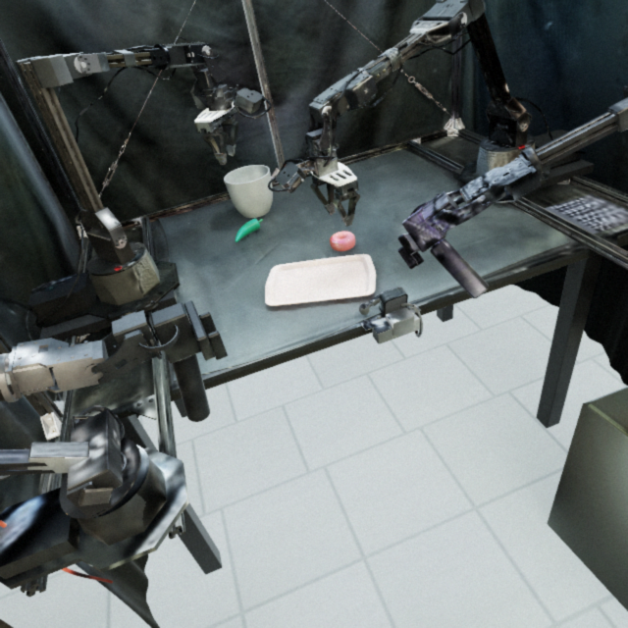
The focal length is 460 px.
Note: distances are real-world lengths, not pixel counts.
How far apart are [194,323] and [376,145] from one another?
47.17 inches

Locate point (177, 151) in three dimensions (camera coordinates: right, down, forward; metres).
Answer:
(-0.384, -0.455, 1.295)

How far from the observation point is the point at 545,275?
1517 millimetres

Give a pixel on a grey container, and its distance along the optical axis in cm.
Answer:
(247, 193), 119.3 cm

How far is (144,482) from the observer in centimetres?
55.0

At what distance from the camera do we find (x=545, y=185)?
1.10m

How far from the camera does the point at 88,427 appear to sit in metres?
0.55

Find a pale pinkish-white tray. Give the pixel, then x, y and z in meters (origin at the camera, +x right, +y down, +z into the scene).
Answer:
[328, 271], at (0.031, -0.092, 0.991)

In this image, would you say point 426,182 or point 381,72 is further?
point 426,182

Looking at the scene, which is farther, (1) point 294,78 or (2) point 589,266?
(1) point 294,78

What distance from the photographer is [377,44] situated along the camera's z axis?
1315 mm

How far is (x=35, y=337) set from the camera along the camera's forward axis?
1017 millimetres

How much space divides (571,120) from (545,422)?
0.89m

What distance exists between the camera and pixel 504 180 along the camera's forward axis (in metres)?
0.62

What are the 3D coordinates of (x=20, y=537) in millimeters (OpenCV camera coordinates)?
(-352, 267, 553)

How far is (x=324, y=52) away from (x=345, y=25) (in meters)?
0.09

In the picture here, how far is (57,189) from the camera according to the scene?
4.099 ft

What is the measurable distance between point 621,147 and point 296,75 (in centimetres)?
85.5

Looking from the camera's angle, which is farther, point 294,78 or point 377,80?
point 294,78
